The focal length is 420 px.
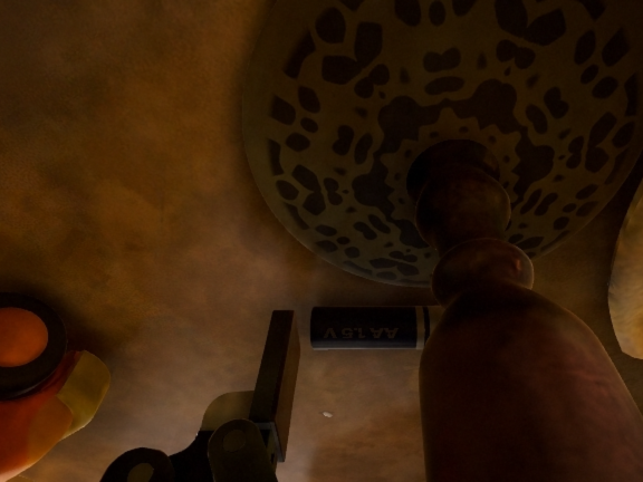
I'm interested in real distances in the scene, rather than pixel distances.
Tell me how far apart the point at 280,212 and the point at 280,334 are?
37 mm

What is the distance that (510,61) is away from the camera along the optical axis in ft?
0.244

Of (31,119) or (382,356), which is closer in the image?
(31,119)

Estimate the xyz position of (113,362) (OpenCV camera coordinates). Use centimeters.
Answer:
(-8.2, 4.8, 17.7)

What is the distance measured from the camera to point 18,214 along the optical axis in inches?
5.08

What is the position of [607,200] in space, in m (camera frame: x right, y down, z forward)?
(0.073, -0.010, 0.100)

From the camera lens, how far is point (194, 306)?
5.90 inches

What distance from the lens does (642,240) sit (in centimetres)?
9.8

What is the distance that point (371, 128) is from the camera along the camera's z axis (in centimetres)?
8.4

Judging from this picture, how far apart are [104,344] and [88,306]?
22mm

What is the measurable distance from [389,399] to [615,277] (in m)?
0.107

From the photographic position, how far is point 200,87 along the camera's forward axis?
0.099 m

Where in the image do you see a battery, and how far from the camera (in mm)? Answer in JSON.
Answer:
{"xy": [382, 334], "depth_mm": 131}

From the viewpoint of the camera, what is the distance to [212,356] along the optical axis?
169 mm

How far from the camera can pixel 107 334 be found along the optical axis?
0.164 metres

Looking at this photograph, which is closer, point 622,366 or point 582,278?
point 582,278

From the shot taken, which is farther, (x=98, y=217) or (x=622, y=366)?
(x=622, y=366)
